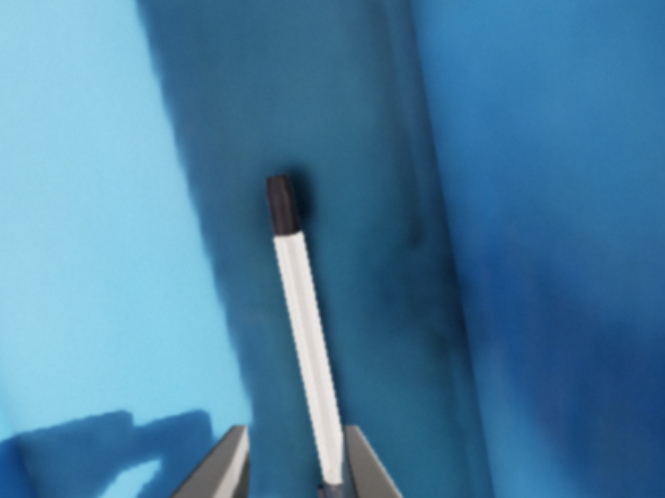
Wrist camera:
In the depth comparison of the pen at (311, 327) and pixel (196, 485), the closer one is pixel (196, 485).
The distance from the camera to pixel (62, 202) is 13.6 centimetres.
A straight line from pixel (586, 88) to the pen at (311, 327) would be 8.8 centimetres long.
Relative to the camera, pixel (432, 487) sits at a depth of 16.2 centimetres.
The camera is separated from pixel (131, 471) by 15.0 centimetres.
The distance from pixel (131, 471) to pixel (62, 202) is 8.2 centimetres.
The direct distance between pixel (361, 118) and pixel (432, 487) works out to 11.8 centimetres.
